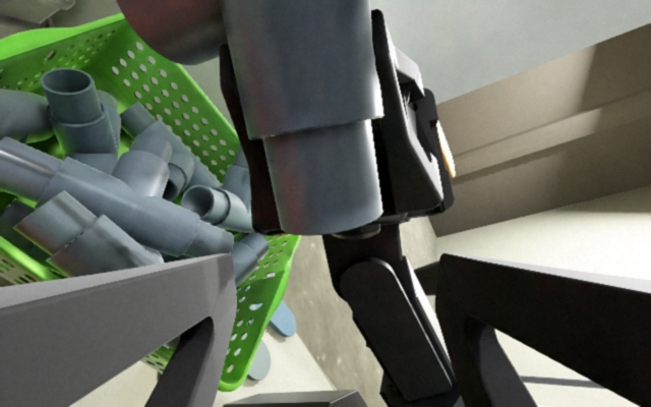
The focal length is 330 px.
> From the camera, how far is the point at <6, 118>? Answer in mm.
Around 193 millimetres
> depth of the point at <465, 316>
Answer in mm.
Around 58 millimetres
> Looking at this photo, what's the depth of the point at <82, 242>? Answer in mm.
Around 183 millimetres
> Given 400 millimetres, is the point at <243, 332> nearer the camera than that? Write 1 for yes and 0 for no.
1
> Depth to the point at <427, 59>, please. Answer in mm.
Around 335 millimetres
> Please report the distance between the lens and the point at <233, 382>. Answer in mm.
Around 275 millimetres
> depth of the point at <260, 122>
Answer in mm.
Around 78 millimetres
